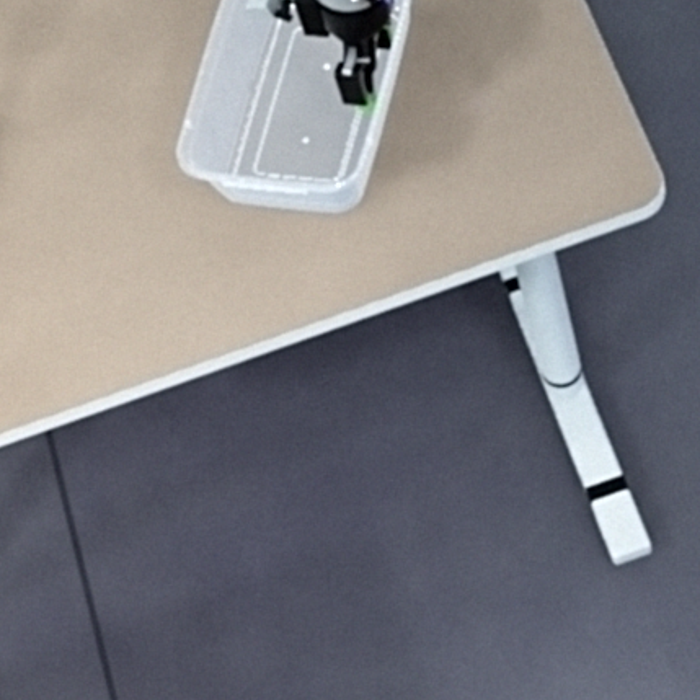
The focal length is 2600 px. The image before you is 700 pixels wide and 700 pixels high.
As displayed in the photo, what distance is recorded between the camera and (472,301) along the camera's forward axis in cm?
380.0

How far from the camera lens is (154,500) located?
147.14 inches

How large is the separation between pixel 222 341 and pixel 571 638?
94.5 cm

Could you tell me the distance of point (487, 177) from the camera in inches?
110.89

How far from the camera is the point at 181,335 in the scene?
2791 mm

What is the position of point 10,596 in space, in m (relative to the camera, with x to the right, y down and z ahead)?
(-0.484, 0.352, 3.704)

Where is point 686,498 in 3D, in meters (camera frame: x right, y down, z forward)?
(0.458, 0.202, 3.588)

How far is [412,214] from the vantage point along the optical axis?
281.1cm

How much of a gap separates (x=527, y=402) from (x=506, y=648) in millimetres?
373

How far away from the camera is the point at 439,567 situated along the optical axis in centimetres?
360.5

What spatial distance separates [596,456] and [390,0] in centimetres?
105.7

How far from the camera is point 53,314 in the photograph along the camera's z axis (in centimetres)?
283.4

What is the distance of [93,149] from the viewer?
9.621 feet

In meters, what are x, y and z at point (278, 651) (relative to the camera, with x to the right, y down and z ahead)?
(-0.099, 0.414, 3.587)

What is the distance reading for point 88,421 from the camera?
382.1 cm
